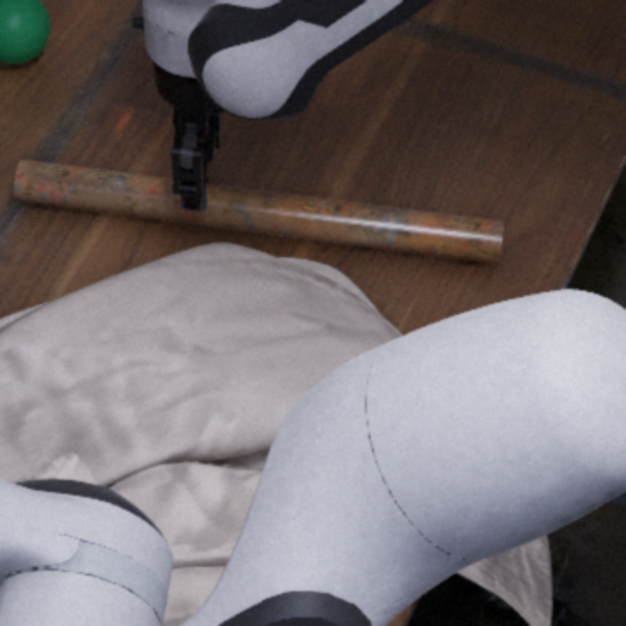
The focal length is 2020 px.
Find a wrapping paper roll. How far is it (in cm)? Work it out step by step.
Location: (228, 213)
Endpoints: (15, 179), (502, 243)
Span in the image = sqrt((502 - 15)^2 + (243 - 179)^2) = 491 px
True span: about 43.2 cm
Depth = focal length * true span / span in the image = 2020 * 43.2 / 491 = 177.7 cm
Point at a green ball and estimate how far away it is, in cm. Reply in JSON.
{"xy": [18, 23], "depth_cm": 189.4}
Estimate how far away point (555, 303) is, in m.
0.88
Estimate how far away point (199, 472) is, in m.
1.57
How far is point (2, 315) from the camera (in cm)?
176.5
